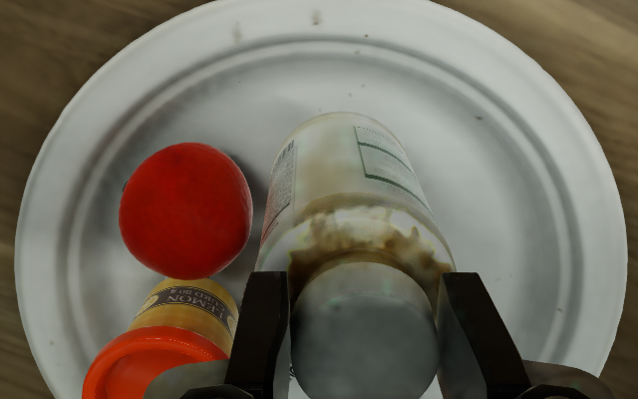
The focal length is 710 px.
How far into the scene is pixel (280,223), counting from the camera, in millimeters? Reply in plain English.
Around 142mm.
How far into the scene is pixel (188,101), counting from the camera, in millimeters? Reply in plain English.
Around 243mm.
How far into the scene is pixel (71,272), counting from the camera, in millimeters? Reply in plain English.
Around 254mm.
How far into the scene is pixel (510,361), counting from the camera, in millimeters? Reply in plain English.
Around 103mm.
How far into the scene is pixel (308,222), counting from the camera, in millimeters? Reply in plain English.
Around 137mm.
